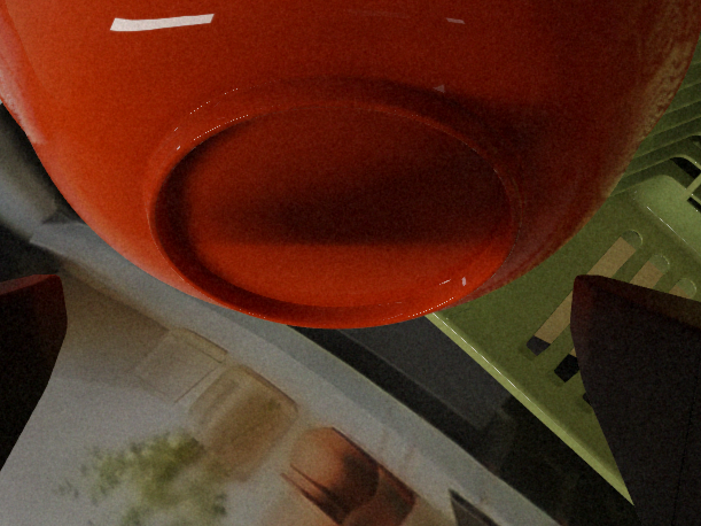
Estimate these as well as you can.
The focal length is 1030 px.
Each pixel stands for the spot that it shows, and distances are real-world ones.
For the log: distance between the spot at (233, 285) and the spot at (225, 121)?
52 mm
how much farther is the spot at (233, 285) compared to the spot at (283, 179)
28 mm
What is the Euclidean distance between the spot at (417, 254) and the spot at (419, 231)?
7 mm
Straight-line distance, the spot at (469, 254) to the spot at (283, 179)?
42 mm
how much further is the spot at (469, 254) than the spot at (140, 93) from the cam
31 mm
